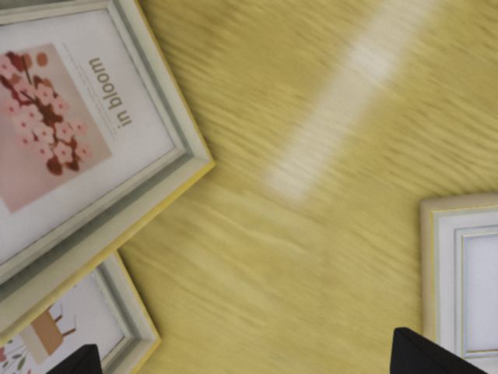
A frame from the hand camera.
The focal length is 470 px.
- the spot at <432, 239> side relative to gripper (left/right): right
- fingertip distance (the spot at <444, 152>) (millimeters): 259
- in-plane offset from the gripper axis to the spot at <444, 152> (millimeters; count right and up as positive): [145, -21]
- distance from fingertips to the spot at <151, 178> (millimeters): 183
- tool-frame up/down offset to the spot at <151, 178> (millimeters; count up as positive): -21
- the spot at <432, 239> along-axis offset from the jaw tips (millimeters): 189
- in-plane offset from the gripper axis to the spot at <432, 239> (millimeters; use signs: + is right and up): [135, -75]
